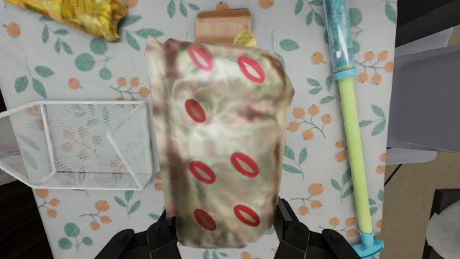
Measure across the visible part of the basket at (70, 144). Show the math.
Real size: about 15.7 cm
Edge pixels: (76, 100), (76, 189)
Apparent size = 189 - 100 = 89 px
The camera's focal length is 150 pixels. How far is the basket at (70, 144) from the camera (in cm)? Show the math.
Depth = focal length * real size / apparent size = 150 * 15.7 / 89 = 26.5 cm
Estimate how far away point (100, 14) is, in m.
0.226
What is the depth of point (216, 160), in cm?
10.2
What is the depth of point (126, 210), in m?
0.306
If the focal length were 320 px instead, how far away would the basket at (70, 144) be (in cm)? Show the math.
Depth = focal length * real size / apparent size = 320 * 15.7 / 89 = 56.4 cm
